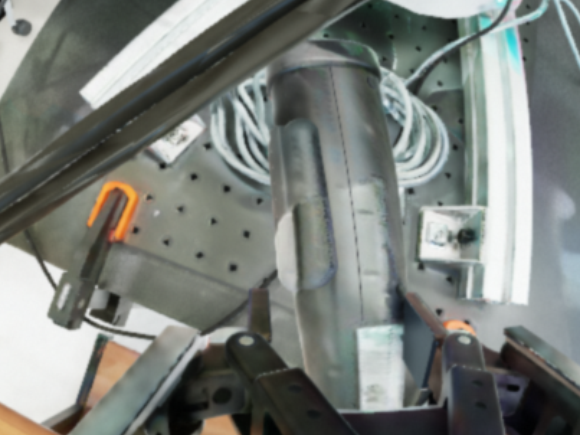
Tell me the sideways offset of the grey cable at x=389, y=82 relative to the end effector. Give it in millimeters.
right 69
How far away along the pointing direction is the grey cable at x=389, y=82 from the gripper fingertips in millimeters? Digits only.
167
